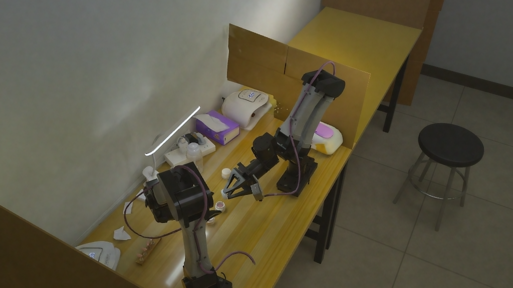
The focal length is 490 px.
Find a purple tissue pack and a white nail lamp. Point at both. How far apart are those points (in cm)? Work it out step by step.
Purple tissue pack: pixel (220, 126), depth ≈ 194.8 cm
White nail lamp: pixel (252, 102), depth ≈ 202.0 cm
Difference in the image plane ≈ 16.2 cm
Depth difference = 202.0 - 194.8 = 7.2 cm
Straight-line distance = √(difference in the image plane² + depth difference²) = √(16.2² + 7.2²) = 17.7 cm
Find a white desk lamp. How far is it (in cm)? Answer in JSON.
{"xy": [151, 175], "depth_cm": 172.7}
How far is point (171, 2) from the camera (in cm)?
159.1
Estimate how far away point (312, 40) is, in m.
2.650
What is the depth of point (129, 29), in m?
1.445
